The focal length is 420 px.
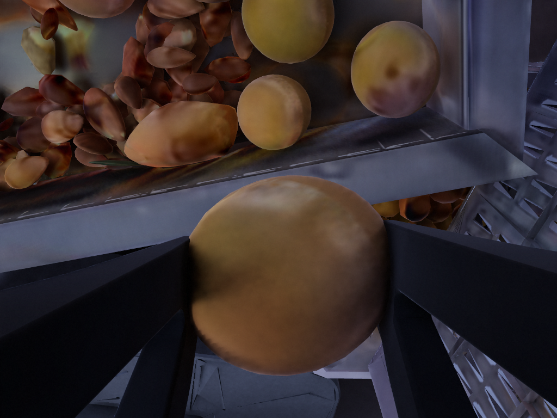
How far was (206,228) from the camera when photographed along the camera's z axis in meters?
0.07

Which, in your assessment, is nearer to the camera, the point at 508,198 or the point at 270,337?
the point at 270,337

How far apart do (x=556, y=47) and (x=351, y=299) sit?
0.36 metres

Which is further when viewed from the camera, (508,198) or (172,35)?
(508,198)

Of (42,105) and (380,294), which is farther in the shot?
(42,105)

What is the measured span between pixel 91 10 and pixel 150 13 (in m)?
0.03

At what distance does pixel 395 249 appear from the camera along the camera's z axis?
65mm

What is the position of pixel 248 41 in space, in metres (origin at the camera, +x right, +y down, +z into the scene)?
(-0.014, -0.080, 0.202)

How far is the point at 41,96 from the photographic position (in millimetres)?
216

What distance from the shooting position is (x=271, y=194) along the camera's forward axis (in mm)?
65

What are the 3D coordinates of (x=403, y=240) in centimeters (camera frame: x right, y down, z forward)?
(1.8, 0.5, 6.1)

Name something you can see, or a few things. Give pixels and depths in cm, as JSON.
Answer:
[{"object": "yellow apricot", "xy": [276, 97], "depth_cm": 19.0}, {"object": "pit", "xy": [127, 85], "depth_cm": 19.6}, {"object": "orange apricot", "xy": [285, 304], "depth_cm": 6.0}]

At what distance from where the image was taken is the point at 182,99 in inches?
8.31

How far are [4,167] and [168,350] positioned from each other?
0.668ft

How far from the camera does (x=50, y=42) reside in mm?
207

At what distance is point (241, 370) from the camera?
51.7cm

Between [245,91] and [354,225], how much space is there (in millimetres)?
151

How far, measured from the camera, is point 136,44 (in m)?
0.20
